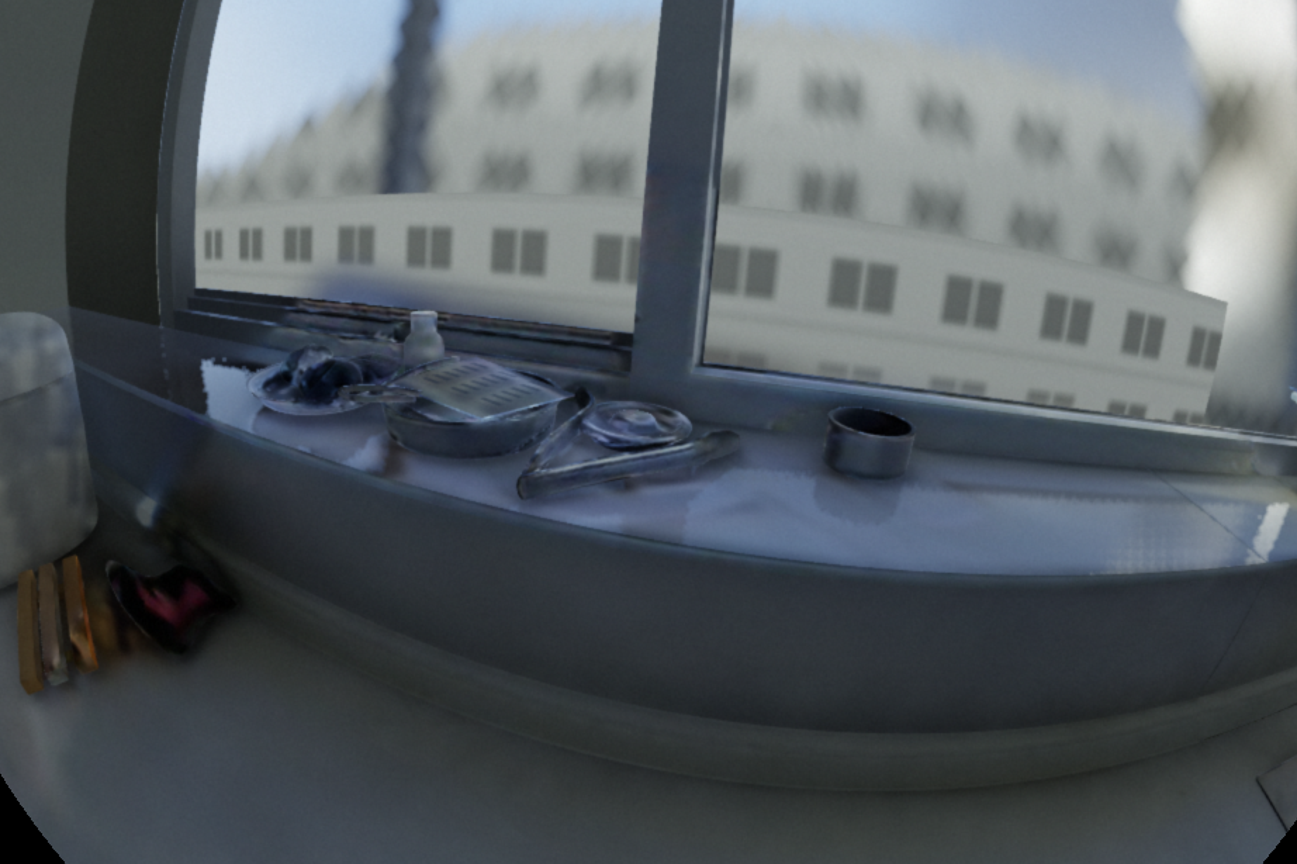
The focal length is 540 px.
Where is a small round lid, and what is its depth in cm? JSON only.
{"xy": [649, 421], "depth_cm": 36.8}
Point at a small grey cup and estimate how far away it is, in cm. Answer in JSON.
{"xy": [889, 448], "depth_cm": 32.3}
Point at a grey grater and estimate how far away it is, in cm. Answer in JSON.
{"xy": [486, 394], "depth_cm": 33.1}
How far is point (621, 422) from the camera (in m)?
0.36
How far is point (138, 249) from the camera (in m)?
0.54
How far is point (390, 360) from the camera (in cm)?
41.6
